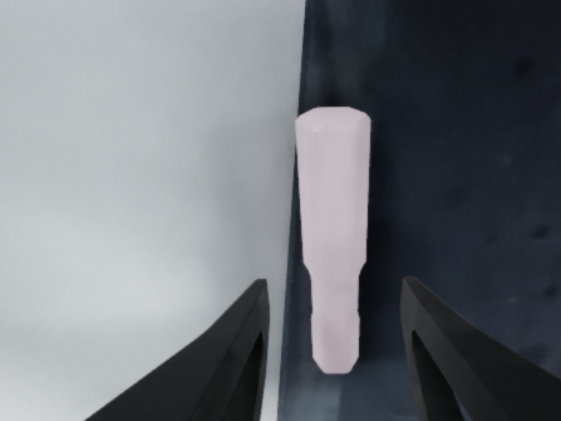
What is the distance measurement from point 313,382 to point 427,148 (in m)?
0.129

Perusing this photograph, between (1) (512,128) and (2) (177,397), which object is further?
(1) (512,128)

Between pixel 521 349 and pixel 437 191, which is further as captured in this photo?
pixel 521 349

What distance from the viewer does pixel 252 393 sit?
0.098 metres

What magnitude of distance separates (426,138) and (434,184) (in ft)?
0.059

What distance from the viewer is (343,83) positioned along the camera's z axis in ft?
0.398

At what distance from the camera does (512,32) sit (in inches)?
4.28

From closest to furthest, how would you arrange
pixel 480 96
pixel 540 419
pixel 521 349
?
pixel 540 419
pixel 480 96
pixel 521 349

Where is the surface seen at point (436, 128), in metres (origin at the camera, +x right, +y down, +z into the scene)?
(0.053, -0.028, 0.126)

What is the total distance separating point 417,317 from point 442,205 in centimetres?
6.0

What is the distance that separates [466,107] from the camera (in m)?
0.121

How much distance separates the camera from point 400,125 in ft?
0.414

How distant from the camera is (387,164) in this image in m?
0.134

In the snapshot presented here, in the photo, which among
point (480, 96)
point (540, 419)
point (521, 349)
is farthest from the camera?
point (521, 349)

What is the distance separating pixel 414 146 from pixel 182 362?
99 mm

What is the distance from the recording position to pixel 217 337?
0.261 feet

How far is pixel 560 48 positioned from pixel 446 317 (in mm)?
92

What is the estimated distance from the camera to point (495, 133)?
12.5cm

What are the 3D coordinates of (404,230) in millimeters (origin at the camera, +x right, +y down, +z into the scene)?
(49, 7, 147)

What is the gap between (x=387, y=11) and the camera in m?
0.110

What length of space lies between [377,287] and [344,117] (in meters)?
0.081

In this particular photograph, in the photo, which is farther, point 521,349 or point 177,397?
point 521,349

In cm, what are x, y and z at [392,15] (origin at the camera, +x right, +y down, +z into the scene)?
(3.3, -5.8, 11.0)
